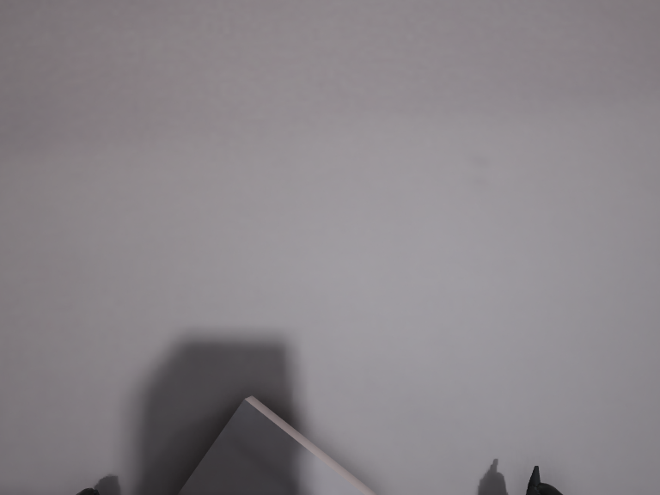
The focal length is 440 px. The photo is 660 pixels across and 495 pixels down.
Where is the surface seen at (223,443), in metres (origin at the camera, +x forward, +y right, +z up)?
(0.098, -0.024, -0.044)

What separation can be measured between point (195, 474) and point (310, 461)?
0.083 ft

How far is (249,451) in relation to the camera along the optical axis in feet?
0.321

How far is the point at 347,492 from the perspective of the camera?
0.096 meters

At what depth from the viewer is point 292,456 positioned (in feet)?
0.320

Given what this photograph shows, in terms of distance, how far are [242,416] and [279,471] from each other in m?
0.014

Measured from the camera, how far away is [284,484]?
0.096 m

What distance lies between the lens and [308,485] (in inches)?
3.78

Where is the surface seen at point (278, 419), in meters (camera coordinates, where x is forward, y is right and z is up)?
(0.106, -0.013, -0.042)

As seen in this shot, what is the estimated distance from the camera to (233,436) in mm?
99

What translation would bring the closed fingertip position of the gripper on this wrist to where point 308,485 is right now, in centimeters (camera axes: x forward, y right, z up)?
(0.3, -0.2, 0.3)

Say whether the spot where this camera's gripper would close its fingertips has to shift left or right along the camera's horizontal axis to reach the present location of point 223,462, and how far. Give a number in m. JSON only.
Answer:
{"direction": "left", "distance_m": 0.021}

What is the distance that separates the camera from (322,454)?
0.346 feet

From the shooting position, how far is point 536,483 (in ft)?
0.301

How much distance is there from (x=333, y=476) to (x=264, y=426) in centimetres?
1.9

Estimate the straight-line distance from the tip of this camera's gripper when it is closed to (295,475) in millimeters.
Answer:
8

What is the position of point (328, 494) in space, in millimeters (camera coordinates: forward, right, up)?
(96, 0, -54)

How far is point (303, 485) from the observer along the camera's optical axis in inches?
3.78
